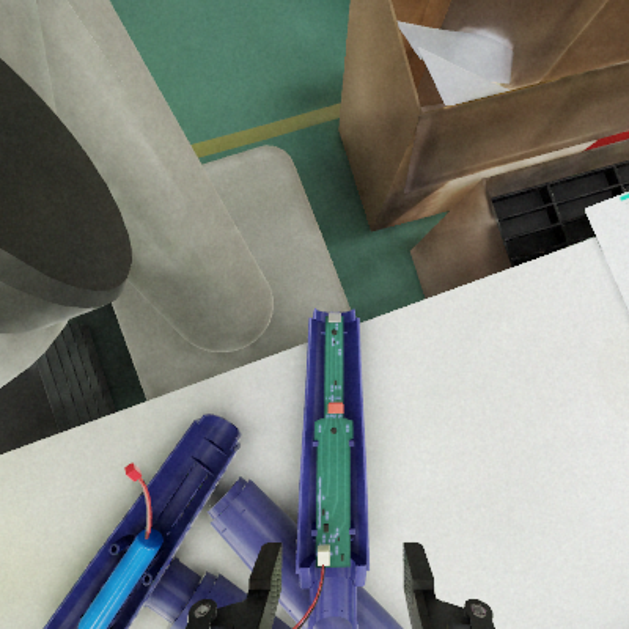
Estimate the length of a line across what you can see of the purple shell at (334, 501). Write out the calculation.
True size ≈ 16.8 cm
Edge pixels: (330, 616), (342, 311)
Apparent size = √((342 − 330)² + (616 − 311)²) = 305 px
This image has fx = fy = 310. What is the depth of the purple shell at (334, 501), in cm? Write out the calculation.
Depth = focal length × true size / apparent size = 310 × 16.8 / 305 = 17.1 cm
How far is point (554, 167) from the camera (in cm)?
59.6
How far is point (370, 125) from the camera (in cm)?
70.9
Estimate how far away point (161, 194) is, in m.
0.340
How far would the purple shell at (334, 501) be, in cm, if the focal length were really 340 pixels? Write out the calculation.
Depth = focal length × true size / apparent size = 340 × 16.8 / 305 = 18.7 cm
